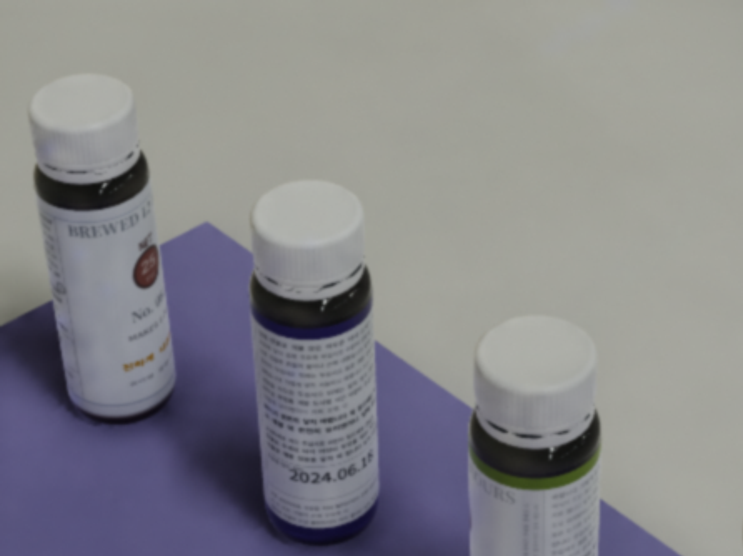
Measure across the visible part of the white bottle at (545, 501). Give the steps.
True span ≈ 2.3 cm
Edge pixels: (469, 501), (599, 501)
Span in the image = 599 − 469 = 130 px
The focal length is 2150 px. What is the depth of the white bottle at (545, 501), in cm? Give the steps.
Depth = focal length × true span / span in the image = 2150 × 2.3 / 130 = 38.0 cm
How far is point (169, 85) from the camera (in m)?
0.587
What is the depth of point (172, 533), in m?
0.446
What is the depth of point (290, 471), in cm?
42.9
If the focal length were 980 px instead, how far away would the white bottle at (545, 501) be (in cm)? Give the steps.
Depth = focal length × true span / span in the image = 980 × 2.3 / 130 = 17.3 cm
